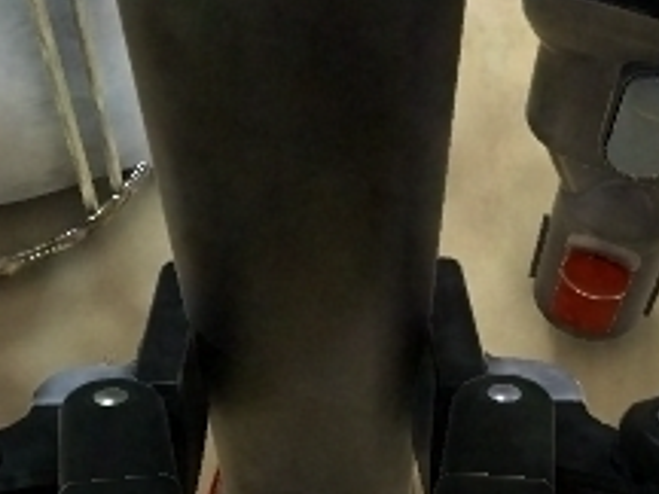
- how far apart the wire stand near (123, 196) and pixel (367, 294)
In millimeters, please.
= 256
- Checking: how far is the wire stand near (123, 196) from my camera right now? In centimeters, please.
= 39.2
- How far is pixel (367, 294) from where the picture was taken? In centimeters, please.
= 14.7
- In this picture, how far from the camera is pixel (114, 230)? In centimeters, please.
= 39.4
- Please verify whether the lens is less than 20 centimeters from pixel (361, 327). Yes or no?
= Yes.
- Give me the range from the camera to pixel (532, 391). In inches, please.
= 5.8
